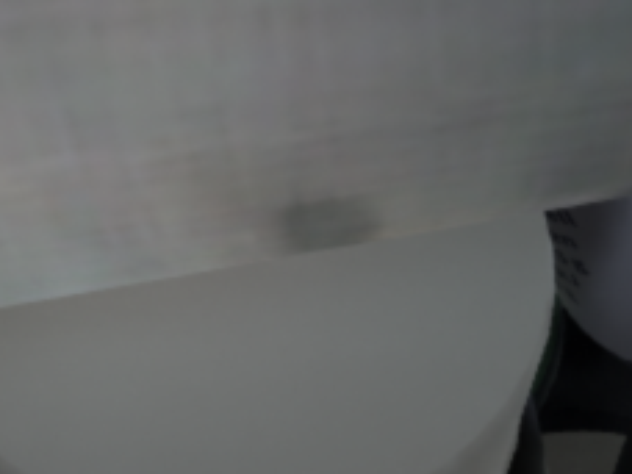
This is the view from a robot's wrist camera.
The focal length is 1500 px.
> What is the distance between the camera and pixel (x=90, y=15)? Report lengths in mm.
62 mm.
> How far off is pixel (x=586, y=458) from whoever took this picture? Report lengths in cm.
20.9 cm.
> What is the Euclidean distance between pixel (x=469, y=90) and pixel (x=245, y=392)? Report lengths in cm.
3.6 cm.
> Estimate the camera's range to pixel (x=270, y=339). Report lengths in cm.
10.0 cm.
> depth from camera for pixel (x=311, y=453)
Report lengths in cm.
9.5 cm.
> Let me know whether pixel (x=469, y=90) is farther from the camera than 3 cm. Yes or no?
Yes.
